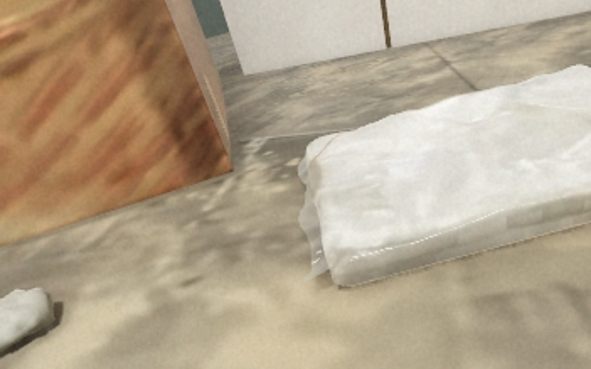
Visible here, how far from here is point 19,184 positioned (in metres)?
0.320

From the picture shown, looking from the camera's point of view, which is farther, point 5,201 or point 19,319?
point 5,201

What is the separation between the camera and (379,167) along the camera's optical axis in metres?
0.217

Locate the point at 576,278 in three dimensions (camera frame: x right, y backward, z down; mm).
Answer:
(111, -141, 37)

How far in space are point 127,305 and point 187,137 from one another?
153 mm

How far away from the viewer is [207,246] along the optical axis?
0.799 ft

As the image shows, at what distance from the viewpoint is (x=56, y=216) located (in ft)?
1.093

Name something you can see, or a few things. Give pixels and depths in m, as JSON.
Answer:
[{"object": "crumpled white wad", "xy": [19, 314], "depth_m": 0.203}]

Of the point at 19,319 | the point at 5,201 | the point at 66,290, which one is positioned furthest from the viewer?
the point at 5,201

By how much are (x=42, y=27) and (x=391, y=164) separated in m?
0.242

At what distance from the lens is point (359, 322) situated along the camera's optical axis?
0.153 metres

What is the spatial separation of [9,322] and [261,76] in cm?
56.1

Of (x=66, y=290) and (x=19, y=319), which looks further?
(x=66, y=290)

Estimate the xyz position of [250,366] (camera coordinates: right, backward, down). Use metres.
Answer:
(-0.017, -0.149, 0.073)

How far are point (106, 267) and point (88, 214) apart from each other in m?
0.098

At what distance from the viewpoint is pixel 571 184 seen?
16.2cm

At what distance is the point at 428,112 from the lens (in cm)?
28.3

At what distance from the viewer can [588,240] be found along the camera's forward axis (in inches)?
6.19
